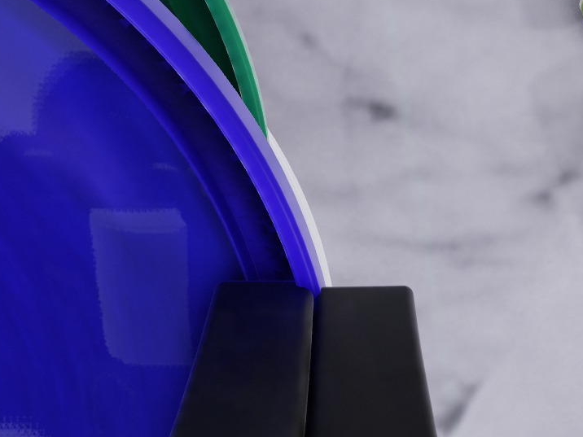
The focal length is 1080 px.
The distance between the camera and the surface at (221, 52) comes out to 10.5 centimetres.
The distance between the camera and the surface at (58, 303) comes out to 8.1 centimetres.
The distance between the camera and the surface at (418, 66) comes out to 22.9 centimetres.
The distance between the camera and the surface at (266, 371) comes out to 6.3 centimetres.
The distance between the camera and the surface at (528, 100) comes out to 23.1 centimetres.
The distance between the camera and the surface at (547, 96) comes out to 23.0 centimetres.
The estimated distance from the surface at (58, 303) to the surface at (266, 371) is 2.4 centimetres.
